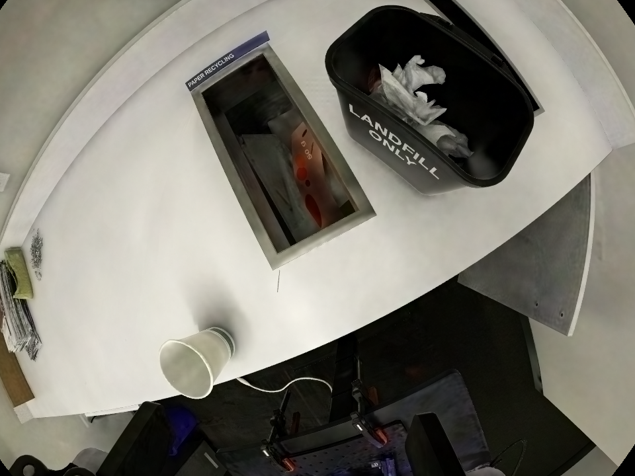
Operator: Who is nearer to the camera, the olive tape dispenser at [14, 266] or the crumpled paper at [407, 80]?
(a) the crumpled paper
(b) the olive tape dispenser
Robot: a
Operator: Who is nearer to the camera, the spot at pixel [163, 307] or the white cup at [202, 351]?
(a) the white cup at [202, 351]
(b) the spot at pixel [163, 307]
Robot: a
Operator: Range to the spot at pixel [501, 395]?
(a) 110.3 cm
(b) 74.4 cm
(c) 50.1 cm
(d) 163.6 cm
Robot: a
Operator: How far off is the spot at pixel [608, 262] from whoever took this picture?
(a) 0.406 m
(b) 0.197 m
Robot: a
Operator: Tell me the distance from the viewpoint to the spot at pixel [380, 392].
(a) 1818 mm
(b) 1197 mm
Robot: b
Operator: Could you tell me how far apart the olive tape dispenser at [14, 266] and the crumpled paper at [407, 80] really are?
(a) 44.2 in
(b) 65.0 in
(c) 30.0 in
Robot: a
